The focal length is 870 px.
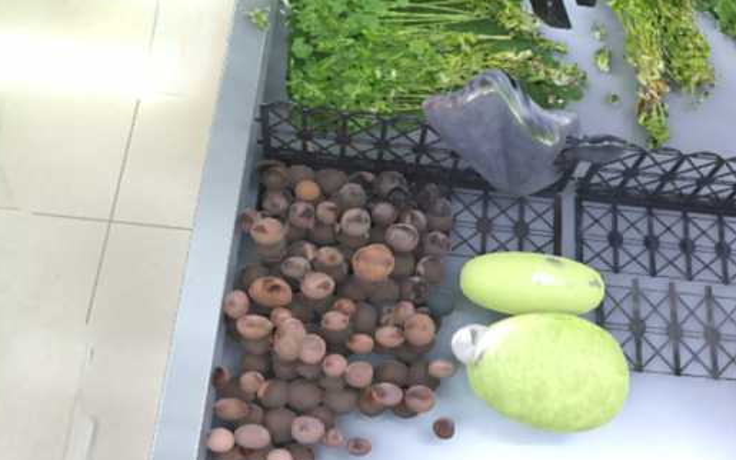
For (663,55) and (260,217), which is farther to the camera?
(663,55)

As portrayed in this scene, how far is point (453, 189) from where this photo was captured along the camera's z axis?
1.02 metres

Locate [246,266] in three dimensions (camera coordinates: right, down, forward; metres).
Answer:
(-0.132, 0.039, 0.946)

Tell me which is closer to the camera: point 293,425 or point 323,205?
point 293,425

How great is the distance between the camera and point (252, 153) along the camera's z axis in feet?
3.32

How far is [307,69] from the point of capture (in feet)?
3.50

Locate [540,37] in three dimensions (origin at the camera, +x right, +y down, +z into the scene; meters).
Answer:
(0.224, -0.249, 1.112)

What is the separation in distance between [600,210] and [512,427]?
0.29 m

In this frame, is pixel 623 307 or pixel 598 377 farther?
pixel 623 307

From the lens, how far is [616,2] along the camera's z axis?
109.9 cm

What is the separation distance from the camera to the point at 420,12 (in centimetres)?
112.3

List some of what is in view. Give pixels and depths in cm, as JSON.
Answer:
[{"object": "cilantro plant", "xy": [478, 63], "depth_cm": 102.2}, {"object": "dark grey cloth", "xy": [528, 132], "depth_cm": 87.4}, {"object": "lattice panel", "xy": [675, 336], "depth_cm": 96.3}, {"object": "large yellow-green oval produce", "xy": [572, 373], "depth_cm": 82.1}]

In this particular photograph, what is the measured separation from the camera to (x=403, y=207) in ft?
3.21

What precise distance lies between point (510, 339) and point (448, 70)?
1.118 ft

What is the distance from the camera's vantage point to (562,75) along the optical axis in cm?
105.8

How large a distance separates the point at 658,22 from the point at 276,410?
715mm

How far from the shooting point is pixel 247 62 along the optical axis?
1.01m

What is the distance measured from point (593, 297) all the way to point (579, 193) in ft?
0.51
